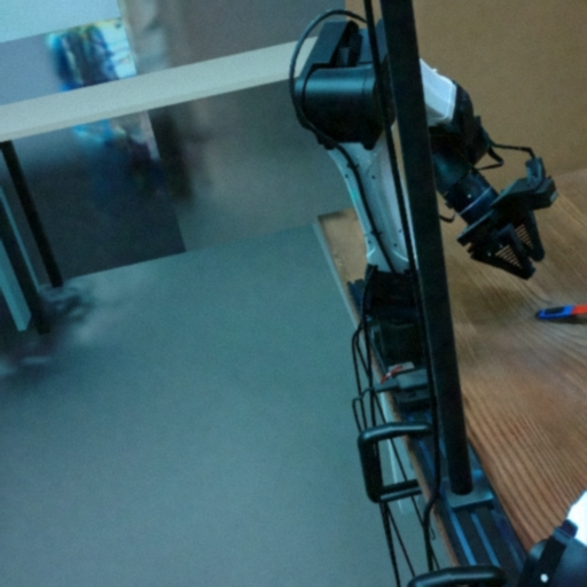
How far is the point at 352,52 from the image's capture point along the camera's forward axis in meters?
0.82

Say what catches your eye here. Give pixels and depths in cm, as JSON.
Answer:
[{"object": "black cable", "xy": [401, 205], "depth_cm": 66.9}]

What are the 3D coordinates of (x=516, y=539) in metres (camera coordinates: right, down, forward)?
(0.211, 0.233, 0.741)

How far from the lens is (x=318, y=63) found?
80.4cm

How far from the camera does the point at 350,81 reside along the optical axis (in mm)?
769

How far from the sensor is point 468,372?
39.77 inches

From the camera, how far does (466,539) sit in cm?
75.3

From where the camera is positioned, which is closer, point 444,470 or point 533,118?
point 444,470

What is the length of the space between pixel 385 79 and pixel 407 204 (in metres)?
0.17

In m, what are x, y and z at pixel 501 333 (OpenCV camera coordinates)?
(0.286, 0.054, 1.073)

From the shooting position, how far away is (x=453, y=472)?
2.555ft

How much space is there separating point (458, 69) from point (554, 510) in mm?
841

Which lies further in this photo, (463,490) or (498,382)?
(498,382)

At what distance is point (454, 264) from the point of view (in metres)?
1.27

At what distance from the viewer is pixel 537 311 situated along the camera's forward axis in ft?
3.62

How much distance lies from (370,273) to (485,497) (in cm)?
30.1

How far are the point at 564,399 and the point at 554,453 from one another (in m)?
0.10
